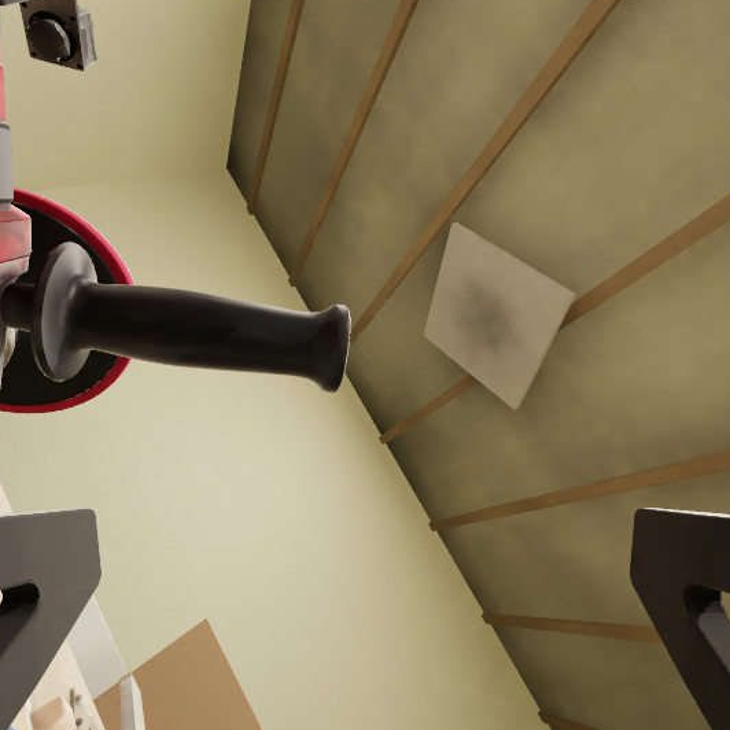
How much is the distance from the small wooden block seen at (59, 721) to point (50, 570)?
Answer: Just about 0.50 meters.
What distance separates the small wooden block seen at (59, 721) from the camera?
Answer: Roughly 0.41 meters from the viewpoint.
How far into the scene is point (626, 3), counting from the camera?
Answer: It's about 1.30 meters away.
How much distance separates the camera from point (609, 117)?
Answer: I'd say 1.43 meters.
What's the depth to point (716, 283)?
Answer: About 1.35 meters.
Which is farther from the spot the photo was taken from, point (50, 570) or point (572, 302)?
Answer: That's point (572, 302).
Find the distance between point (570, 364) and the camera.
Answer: 1.85 meters.
